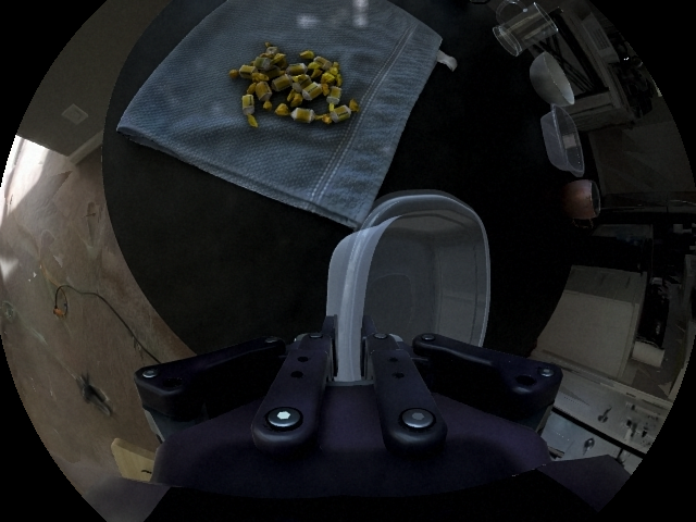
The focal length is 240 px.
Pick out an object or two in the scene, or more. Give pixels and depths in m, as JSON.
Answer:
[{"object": "clear glass mug", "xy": [517, 44], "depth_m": 0.323}, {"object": "bowl", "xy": [542, 70], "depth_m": 0.318}, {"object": "copper mug", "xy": [588, 204], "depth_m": 0.336}, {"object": "empty clear plastic container", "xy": [560, 128], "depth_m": 0.414}, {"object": "yellow candy", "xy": [247, 104], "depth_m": 0.208}]

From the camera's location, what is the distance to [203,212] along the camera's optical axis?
22.6 cm

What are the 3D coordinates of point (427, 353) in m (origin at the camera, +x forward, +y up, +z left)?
(0.082, -0.034, -0.029)

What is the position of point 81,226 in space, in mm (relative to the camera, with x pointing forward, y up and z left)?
(653, 163, 1268)

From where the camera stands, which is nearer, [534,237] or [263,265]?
[263,265]

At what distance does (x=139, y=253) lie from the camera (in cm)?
20.4

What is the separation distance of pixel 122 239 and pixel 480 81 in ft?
2.01

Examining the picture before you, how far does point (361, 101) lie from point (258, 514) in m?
0.34

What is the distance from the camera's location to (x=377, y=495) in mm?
25

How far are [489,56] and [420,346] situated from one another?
61.2cm

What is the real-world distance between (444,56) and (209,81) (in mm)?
368

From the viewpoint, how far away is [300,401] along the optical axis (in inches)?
1.74

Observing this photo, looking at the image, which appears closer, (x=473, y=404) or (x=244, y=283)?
(x=473, y=404)

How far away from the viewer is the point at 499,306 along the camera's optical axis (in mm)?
365

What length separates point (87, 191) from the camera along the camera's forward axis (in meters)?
0.65

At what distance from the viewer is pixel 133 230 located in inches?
7.86

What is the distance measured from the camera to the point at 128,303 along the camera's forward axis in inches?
30.51
